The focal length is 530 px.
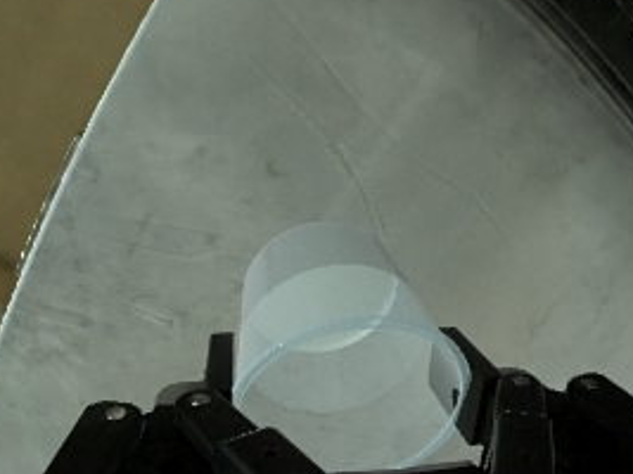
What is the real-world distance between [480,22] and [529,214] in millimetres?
103

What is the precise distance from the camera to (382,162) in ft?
0.769

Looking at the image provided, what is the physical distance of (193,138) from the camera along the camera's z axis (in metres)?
0.214

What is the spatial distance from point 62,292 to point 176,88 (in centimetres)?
11.7

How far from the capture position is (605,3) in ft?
0.533

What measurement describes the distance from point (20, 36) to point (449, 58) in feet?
1.531

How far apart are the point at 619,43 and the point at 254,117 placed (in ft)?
0.490

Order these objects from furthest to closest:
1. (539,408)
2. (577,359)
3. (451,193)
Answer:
(577,359) → (451,193) → (539,408)

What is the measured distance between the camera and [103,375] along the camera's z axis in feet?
0.881

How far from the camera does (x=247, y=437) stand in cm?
9.3

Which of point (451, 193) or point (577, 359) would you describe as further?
point (577, 359)

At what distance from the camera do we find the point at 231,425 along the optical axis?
10.3 centimetres

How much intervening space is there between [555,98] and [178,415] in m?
0.218

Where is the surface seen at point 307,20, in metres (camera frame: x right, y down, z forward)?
(-0.002, -0.085, 0.198)

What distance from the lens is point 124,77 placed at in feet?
0.642

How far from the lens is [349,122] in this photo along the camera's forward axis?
0.730 ft

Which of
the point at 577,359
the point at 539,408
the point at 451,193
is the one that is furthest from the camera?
the point at 577,359

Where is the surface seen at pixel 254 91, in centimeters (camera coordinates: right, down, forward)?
(-2.4, -5.9, 20.9)

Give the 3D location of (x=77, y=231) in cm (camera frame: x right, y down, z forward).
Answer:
(-10.8, -0.3, 22.4)

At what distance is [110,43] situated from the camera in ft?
1.635

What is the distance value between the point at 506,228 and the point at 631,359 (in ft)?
0.605

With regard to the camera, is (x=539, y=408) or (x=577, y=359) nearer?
(x=539, y=408)
